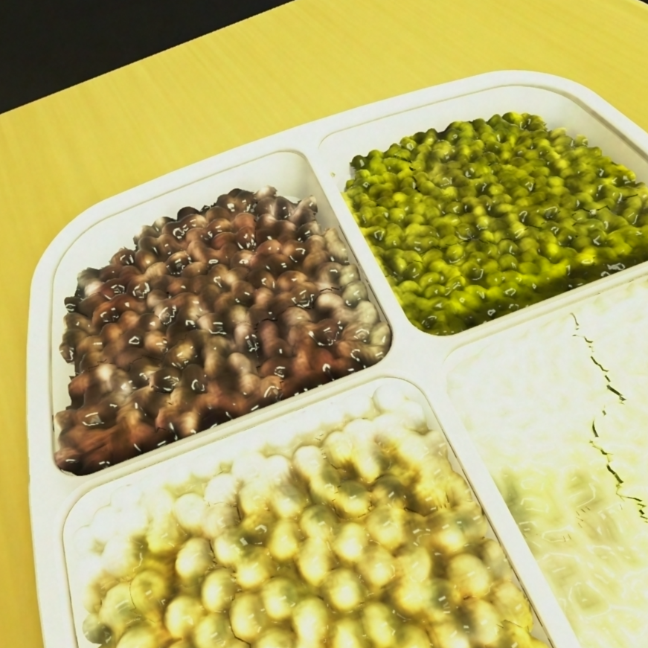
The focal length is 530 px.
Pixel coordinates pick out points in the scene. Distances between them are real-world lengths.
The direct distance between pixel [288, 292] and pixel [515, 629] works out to 8.1 cm.
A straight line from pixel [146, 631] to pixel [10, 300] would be 11.0 cm long.
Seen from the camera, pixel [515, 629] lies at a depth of 8.8 cm.
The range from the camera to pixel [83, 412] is 11.5 cm.
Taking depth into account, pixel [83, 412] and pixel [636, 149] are 14.9 cm apart.
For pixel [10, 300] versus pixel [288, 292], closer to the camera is pixel [288, 292].
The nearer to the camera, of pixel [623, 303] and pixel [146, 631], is pixel [146, 631].
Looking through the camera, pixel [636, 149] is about 13.5 cm away.
